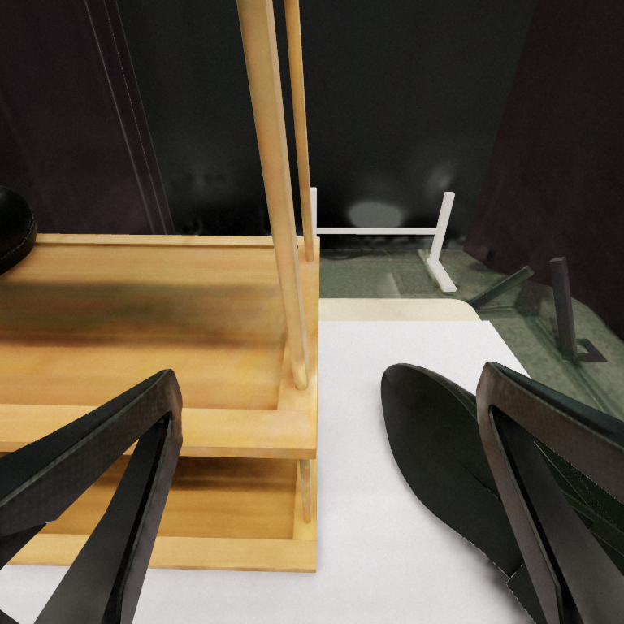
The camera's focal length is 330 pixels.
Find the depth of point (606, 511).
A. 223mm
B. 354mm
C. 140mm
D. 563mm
A
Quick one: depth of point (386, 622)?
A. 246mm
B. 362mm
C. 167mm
A
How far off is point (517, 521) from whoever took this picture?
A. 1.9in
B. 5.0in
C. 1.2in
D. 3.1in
D
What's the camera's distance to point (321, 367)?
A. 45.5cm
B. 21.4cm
A
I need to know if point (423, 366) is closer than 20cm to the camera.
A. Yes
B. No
B
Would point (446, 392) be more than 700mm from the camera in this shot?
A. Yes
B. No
B
